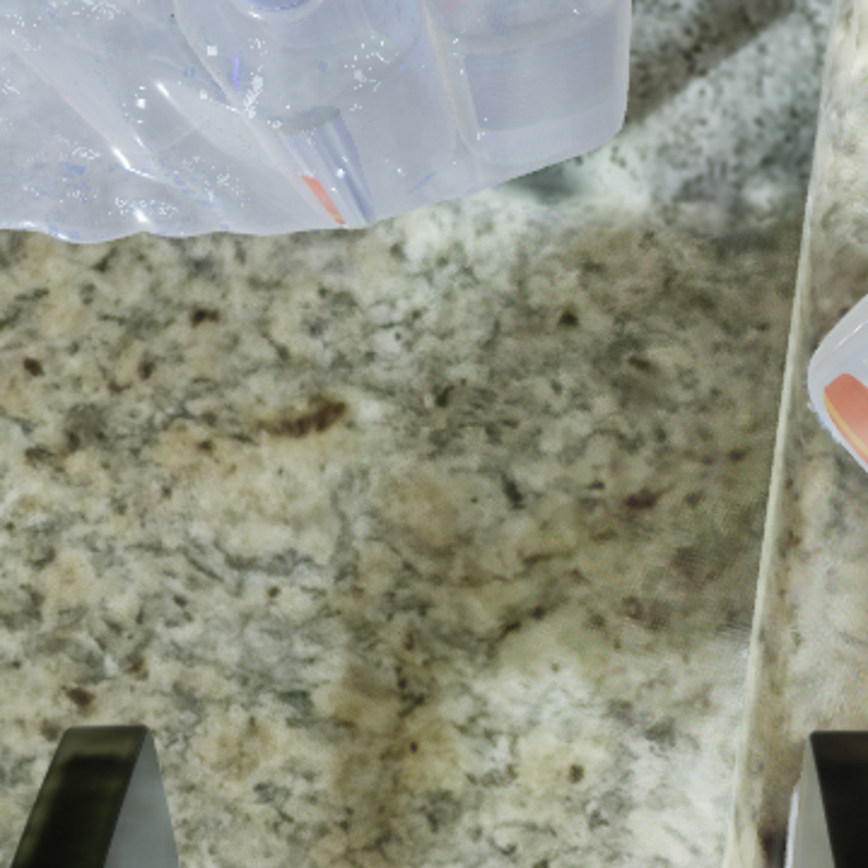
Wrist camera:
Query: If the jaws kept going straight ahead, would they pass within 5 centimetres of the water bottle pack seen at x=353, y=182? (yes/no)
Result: no
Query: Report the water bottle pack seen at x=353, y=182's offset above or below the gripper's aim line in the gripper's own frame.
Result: Go 8.3 centimetres down.
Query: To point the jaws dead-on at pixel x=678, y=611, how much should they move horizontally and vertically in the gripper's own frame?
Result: The gripper should go 5.3 centimetres to the right and 23.2 centimetres down.
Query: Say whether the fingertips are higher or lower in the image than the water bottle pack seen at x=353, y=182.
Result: In the image, the fingertips appear lower than the water bottle pack seen at x=353, y=182.
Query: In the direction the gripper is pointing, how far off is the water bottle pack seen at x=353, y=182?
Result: Roughly 36.7 centimetres.
